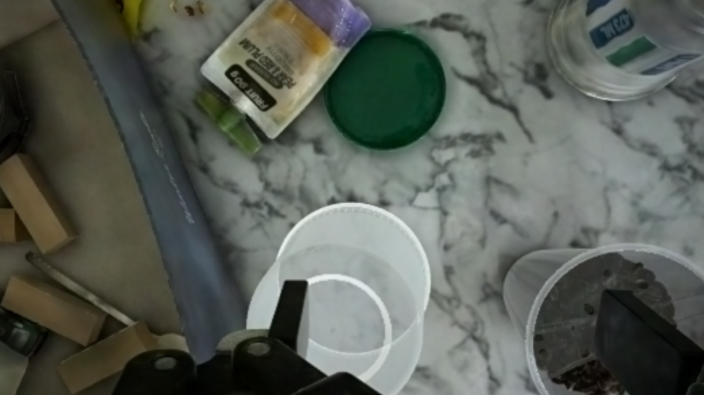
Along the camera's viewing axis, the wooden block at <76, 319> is 37.6 cm out.
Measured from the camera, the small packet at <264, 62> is 36.2 cm away.
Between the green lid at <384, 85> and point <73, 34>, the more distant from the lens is the green lid at <384, 85>.
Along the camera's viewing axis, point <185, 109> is 38.7 cm out.
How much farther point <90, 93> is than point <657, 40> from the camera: 10.8 cm.
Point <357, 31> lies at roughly 35.9 cm from the camera.
